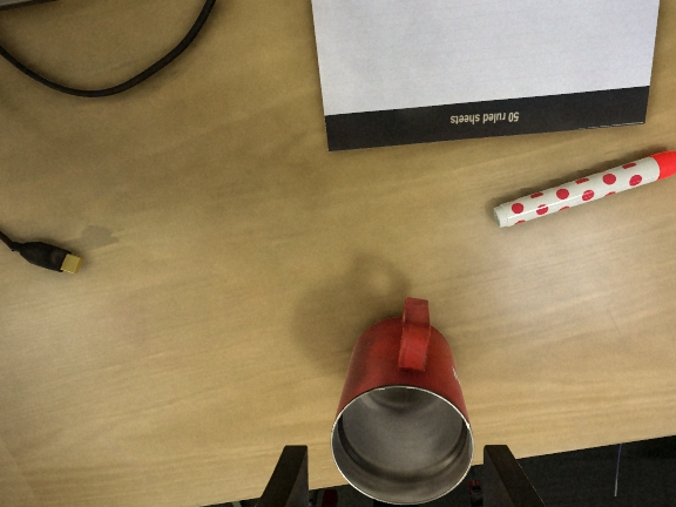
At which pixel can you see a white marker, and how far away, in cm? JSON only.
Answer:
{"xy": [541, 207], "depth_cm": 22.7}

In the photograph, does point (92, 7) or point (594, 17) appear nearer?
point (594, 17)

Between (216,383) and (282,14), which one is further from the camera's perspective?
(216,383)

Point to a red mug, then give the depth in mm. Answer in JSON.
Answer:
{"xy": [393, 366], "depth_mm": 212}

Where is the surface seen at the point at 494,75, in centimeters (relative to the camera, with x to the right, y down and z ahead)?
(10.4, -11.7, 22.2)

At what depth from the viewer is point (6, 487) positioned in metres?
0.412

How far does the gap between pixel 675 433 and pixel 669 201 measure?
0.201m

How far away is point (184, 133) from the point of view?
27.9 centimetres

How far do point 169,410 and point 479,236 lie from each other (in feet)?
1.046

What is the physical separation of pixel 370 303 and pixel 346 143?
125mm

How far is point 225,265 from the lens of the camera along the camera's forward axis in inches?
11.85

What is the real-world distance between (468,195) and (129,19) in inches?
10.54

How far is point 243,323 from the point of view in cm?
31.2

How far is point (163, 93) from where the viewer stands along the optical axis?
0.899 ft

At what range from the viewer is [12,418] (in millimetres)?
384

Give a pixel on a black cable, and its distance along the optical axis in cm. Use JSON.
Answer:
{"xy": [116, 89], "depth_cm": 27.4}

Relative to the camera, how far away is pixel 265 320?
0.308 meters

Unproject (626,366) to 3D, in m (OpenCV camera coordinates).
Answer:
(0.234, 0.092, 0.260)

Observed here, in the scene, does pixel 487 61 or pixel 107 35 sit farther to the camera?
pixel 107 35

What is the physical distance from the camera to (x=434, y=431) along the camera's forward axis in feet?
0.825
